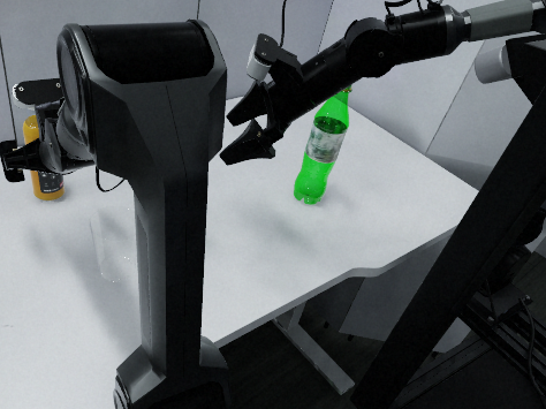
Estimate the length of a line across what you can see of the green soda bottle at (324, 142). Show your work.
True span ≈ 6.0 cm
Edge pixels: (308, 138), (340, 147)
Span in the image = √((340 - 308)² + (147 - 138)²) = 33 px
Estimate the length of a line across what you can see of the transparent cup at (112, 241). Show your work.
True span ≈ 11.5 cm
Edge pixels: (111, 206), (115, 282)
Span in the image = √((115 - 111)² + (282 - 206)²) = 76 px
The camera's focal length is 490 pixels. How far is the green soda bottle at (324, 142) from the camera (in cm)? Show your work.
Depth = focal length · true span / span in the image = 490 · 6.0 / 33 = 89.1 cm
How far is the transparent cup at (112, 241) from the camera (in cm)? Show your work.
Depth = focal length · true span / span in the image = 490 · 11.5 / 76 = 74.1 cm
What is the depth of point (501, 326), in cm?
79.5
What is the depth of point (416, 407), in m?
0.690
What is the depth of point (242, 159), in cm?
68.1
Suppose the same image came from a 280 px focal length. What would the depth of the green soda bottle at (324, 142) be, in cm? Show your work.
Depth = focal length · true span / span in the image = 280 · 6.0 / 33 = 50.9 cm
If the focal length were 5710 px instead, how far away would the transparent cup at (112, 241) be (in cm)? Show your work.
Depth = focal length · true span / span in the image = 5710 · 11.5 / 76 = 864.0 cm
